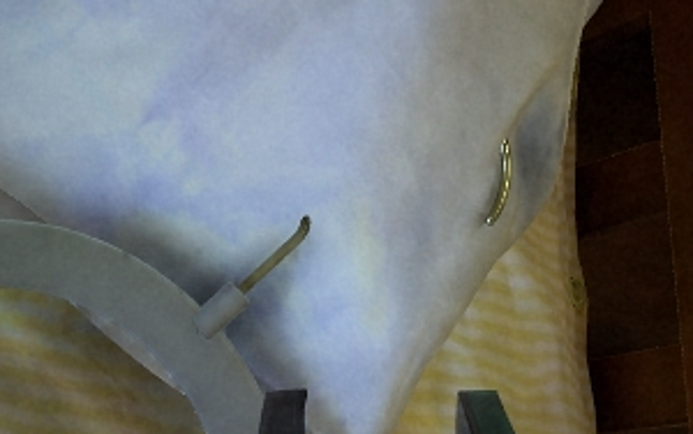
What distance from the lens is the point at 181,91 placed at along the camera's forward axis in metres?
0.271

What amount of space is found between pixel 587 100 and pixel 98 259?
173.5cm

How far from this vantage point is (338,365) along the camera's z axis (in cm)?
28.8

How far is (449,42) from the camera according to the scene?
27.1 cm

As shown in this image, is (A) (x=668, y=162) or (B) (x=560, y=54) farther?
(A) (x=668, y=162)

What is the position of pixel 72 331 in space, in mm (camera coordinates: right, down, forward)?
(-84, 35, 339)

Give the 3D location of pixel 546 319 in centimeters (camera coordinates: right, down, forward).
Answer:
(8.3, 4.3, 46.4)

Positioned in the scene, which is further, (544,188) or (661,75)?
(661,75)

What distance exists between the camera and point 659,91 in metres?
0.506

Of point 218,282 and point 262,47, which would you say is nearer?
point 262,47

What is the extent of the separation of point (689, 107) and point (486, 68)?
24.2 cm

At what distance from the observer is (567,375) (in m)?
0.466

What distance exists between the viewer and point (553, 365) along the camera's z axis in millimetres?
459

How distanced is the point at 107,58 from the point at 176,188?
37 mm

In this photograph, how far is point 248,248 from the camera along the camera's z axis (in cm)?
28.5

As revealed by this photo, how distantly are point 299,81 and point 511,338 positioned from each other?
8.09 inches

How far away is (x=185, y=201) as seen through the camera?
0.283 metres
